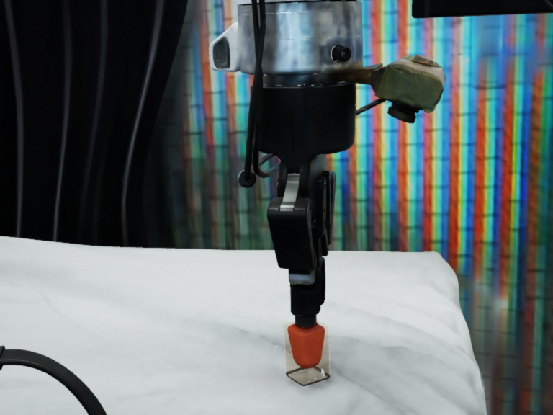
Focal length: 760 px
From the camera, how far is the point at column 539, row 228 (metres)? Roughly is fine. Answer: 1.3 m
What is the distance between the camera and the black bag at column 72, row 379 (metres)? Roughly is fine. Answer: 0.4 m
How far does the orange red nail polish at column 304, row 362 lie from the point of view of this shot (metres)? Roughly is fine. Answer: 0.6 m
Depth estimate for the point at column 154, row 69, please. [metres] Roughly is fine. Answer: 1.2 m
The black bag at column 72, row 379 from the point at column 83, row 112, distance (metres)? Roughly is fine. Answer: 0.9 m
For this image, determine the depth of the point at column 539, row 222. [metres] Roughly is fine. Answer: 1.3 m
